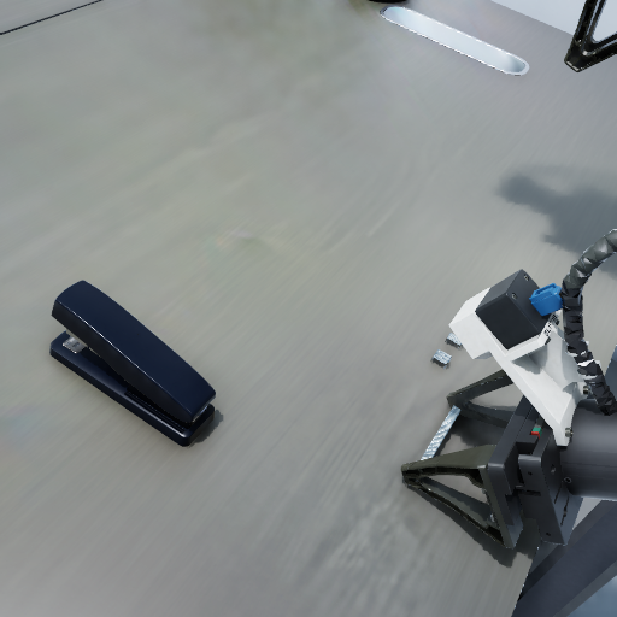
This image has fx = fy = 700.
Where along the depth axis is point <82, 375>, counting from the camera?
18.2 in
distance camera point <460, 252>
25.3 in
How far from the camera would you say point <457, 16> is?
41.1 in
Which one is less deep in the scene, point <285, 41> or point <68, 528>?
point <68, 528>
Relative to point <609, 242>, how far back does point <169, 53> sit?
18.3 in
Not the pixel distance, the real one: how far is point <285, 41> from point <68, 528>?
26.4 in
